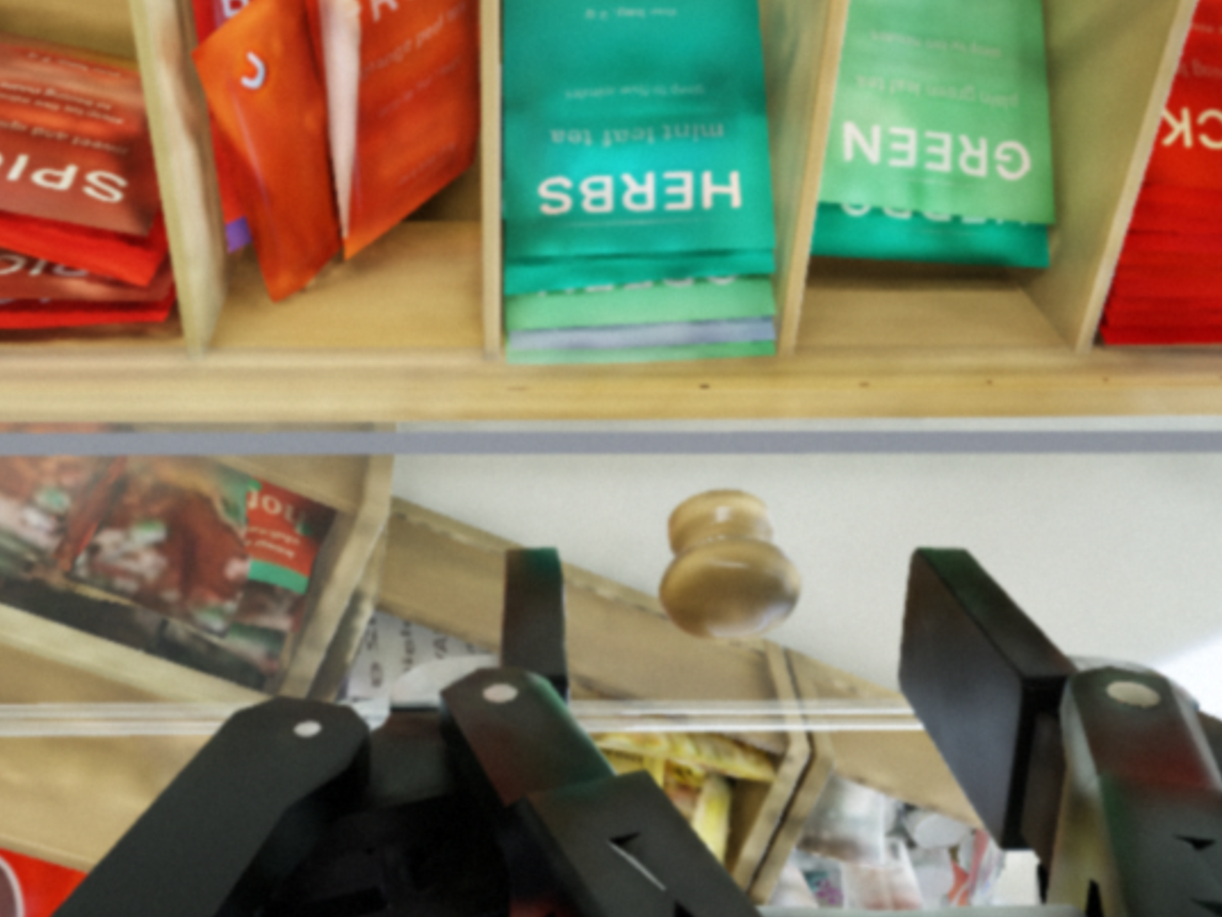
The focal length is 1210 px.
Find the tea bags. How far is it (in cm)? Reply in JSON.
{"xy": [621, 119], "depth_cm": 29.0}
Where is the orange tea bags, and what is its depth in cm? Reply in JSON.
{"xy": [304, 133], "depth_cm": 28.0}
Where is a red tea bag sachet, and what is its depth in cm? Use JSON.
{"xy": [19, 122], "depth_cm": 28.0}
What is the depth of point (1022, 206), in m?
0.290
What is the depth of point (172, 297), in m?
0.282
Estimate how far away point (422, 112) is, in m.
0.303
